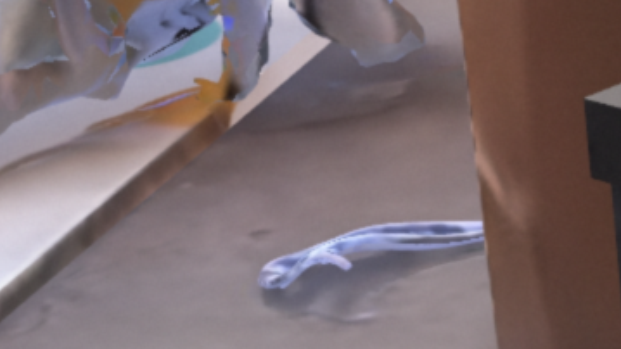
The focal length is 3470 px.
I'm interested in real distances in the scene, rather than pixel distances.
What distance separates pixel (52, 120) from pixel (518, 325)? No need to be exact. 0.4m
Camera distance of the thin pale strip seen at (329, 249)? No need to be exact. 1.3m
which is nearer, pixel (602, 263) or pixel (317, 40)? Pixel (602, 263)
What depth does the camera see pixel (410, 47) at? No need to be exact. 1.5m
